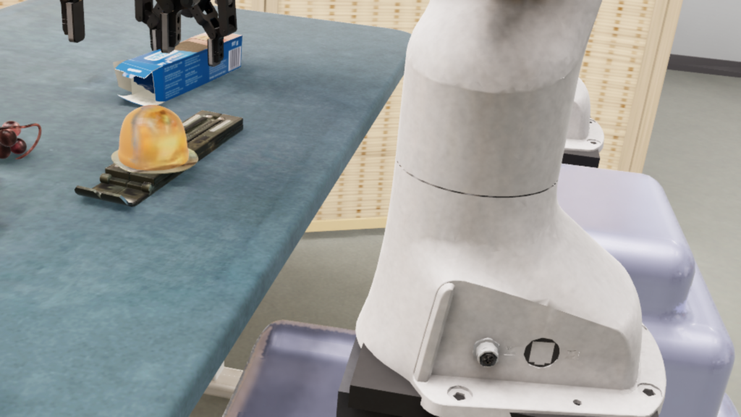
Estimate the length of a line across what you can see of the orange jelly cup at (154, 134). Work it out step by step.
Real span ≈ 7.1 cm
Edge pixels: (154, 105), (154, 173)
Span in the image = 173 − 105 = 68 px
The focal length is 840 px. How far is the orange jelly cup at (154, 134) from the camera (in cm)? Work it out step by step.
Distance = focal length × real span / span in the image = 840 × 7.1 / 68 = 87.7 cm
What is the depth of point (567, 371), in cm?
56.1
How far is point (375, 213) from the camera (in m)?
2.368
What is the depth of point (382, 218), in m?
2.373
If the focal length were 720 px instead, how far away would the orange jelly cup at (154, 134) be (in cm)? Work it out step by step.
Distance = focal length × real span / span in the image = 720 × 7.1 / 68 = 75.2 cm
